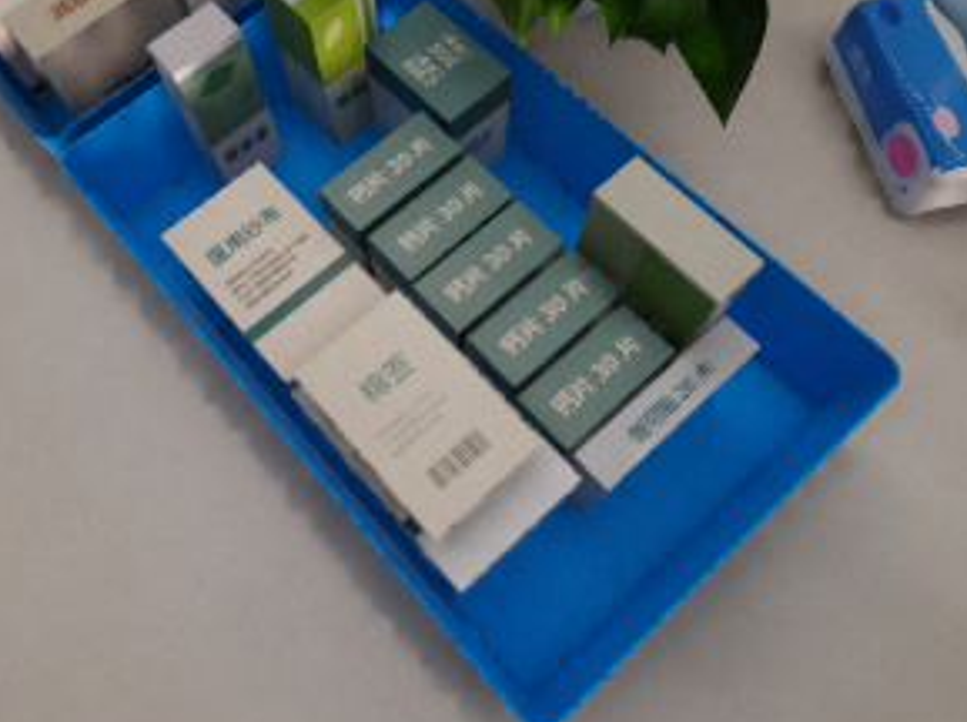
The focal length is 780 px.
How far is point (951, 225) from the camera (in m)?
0.45
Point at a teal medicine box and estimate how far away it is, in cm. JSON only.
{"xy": [480, 289], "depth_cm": 36.8}
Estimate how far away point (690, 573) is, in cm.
34.2
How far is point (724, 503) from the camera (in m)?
0.40
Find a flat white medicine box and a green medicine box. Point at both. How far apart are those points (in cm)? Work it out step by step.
Flat white medicine box: at (453, 416), depth ≈ 33.2 cm
Green medicine box: at (326, 81), depth ≈ 43.7 cm
Offset in the image plane ≈ 18.8 cm
Depth offset = 43.7 − 33.2 = 10.5 cm
Straight-line distance = √(offset in the image plane² + depth offset²) = √(18.8² + 10.5²) = 21.5 cm
